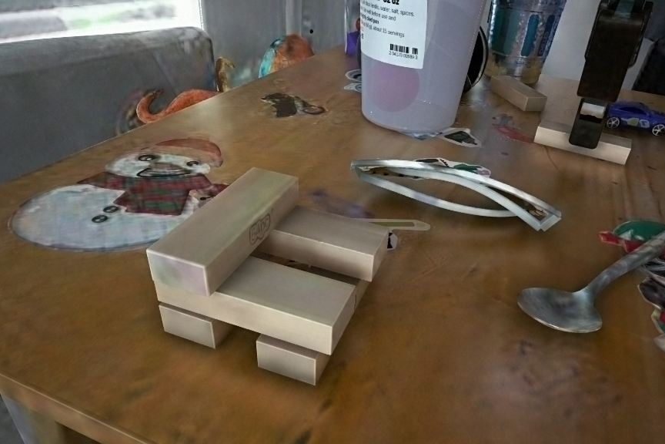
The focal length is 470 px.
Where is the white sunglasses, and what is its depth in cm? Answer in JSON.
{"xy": [515, 201], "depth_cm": 29.3}
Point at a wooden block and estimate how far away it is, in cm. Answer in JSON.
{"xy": [299, 303], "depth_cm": 17.3}
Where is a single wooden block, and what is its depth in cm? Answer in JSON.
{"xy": [536, 102], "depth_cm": 47.9}
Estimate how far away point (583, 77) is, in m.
0.33
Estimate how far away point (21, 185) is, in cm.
28.0
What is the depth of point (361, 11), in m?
0.38
